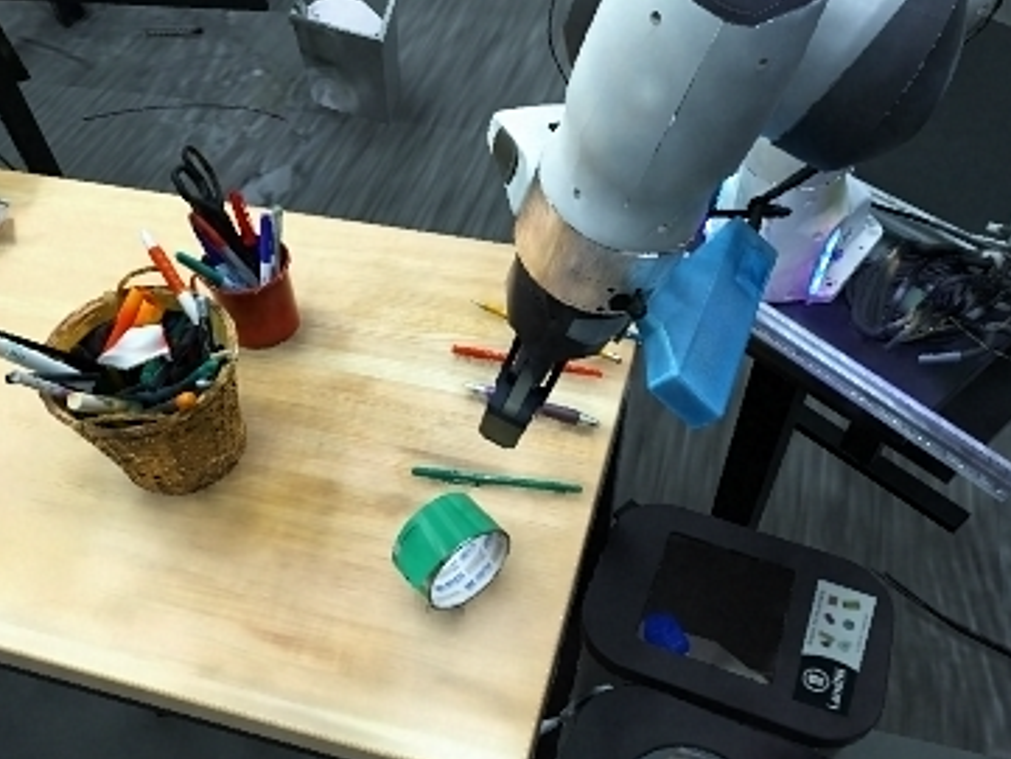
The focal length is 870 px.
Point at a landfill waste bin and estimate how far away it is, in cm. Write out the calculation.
Location: (807, 617)
Endpoints: (585, 593), (890, 663)
Size in the image = √((890 − 585)² + (663 − 593)²) = 313 px
Physical size ≈ 41.4 cm
Depth = focal length × physical size ÷ size in the image = 870 × 41.4 ÷ 313 = 115.1 cm
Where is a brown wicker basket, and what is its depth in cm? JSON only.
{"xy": [194, 455], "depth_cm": 74.6}
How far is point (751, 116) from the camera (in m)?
0.350
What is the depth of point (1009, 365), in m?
0.978
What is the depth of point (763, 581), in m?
1.346
